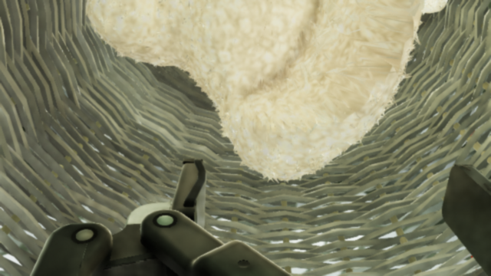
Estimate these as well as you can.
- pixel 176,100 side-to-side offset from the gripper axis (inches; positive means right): -2.7
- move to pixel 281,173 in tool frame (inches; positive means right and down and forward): -0.5, 0.5, 0.9
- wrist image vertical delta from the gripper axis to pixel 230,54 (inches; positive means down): -1.4
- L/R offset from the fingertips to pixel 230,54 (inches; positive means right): -1.3
